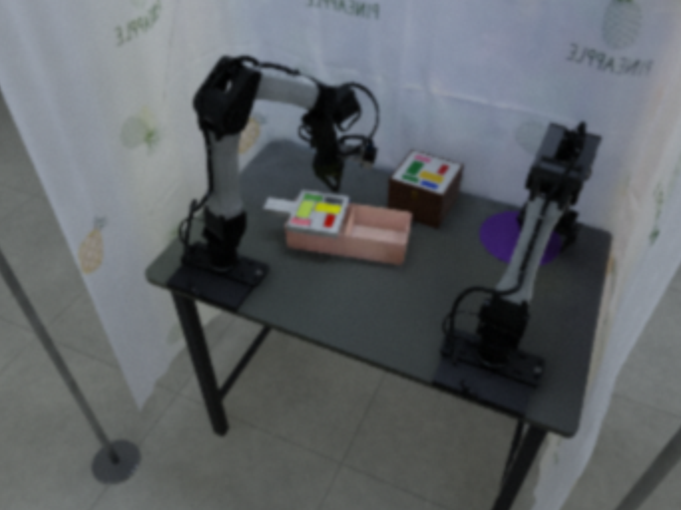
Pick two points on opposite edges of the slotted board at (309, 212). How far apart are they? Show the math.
True size ≈ 18.9 cm
Edge pixels: (265, 205), (344, 218)
Size in the image = √((344 − 265)² + (218 − 205)²) = 80 px
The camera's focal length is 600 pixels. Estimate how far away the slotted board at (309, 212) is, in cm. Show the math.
Distance = focal length × true size / size in the image = 600 × 18.9 / 80 = 141.8 cm
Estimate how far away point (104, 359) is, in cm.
207.4
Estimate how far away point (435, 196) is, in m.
1.405
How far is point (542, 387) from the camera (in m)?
1.153
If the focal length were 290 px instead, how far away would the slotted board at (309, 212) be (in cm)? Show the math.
Distance = focal length × true size / size in the image = 290 × 18.9 / 80 = 68.5 cm
